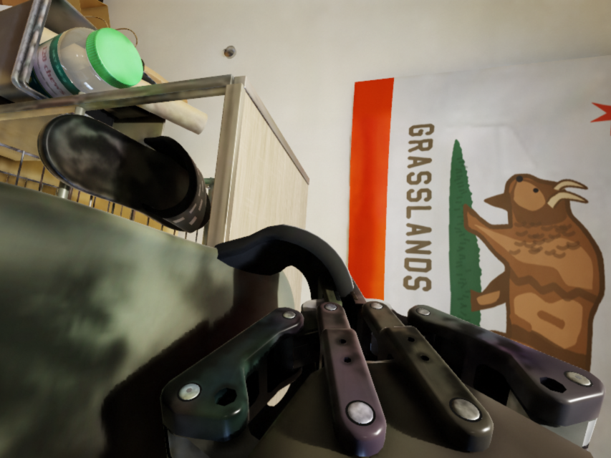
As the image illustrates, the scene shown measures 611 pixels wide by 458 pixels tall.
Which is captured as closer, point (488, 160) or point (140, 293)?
point (140, 293)

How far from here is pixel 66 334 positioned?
7.3cm

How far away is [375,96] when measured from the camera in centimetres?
100.2

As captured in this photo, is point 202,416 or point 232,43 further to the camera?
point 232,43

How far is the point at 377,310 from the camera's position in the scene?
0.394 feet

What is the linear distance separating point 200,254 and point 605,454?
112.2cm

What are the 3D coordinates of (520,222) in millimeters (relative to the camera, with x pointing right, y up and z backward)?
(623, 17, -834)

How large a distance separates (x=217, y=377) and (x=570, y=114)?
3.845 feet

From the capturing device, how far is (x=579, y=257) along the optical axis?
786 millimetres

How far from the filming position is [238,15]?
3.993 feet

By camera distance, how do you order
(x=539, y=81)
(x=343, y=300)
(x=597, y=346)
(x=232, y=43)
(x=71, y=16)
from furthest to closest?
(x=232, y=43) → (x=539, y=81) → (x=597, y=346) → (x=71, y=16) → (x=343, y=300)

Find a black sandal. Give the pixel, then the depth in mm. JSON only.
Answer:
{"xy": [127, 161], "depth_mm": 375}

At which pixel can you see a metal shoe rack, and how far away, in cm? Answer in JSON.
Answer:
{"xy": [255, 201], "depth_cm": 31.1}

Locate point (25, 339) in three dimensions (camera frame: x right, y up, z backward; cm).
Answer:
(-6.4, -2.5, -6.4)

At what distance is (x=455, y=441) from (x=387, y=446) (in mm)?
16

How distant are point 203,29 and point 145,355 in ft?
5.033

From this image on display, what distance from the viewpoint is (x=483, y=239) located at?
0.850 metres

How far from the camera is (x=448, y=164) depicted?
2.977ft

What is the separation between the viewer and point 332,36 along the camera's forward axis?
108.9 centimetres
